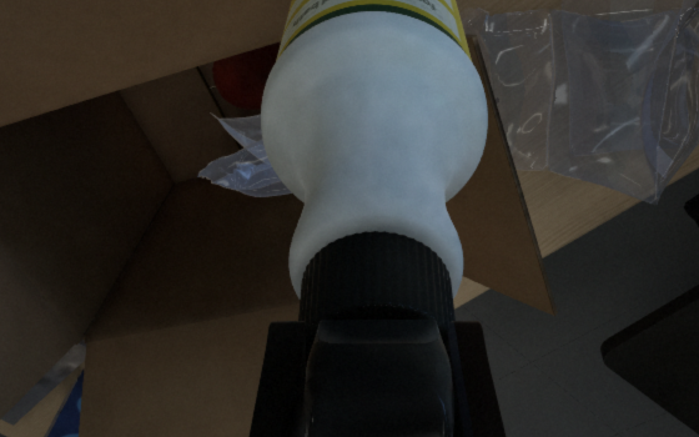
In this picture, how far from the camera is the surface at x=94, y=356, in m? Roughly 0.562 m
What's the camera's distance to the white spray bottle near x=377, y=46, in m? Roughly 0.168 m
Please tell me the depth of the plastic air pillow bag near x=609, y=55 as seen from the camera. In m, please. Roughly 0.552 m
